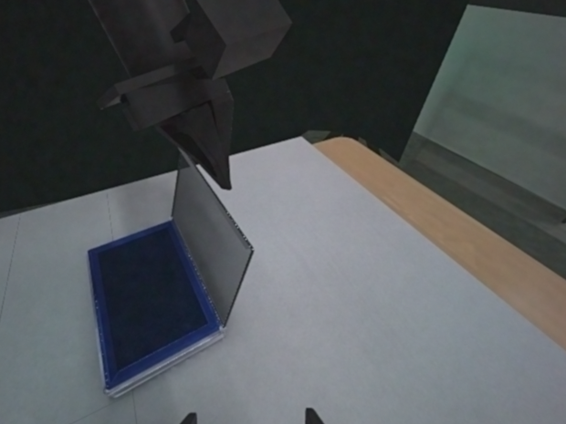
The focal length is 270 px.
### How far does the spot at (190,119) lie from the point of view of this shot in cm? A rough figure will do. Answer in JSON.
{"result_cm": 17}

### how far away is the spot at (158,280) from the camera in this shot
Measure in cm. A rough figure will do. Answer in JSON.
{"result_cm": 23}

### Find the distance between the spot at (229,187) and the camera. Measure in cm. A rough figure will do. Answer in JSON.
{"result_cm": 23}

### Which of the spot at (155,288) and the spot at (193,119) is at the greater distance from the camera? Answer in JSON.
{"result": "spot at (155,288)"}

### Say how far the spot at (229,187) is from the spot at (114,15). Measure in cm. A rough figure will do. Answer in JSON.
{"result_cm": 13}

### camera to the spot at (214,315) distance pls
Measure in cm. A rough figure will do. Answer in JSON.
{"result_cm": 21}

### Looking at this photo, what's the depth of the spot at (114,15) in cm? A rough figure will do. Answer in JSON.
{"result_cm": 15}

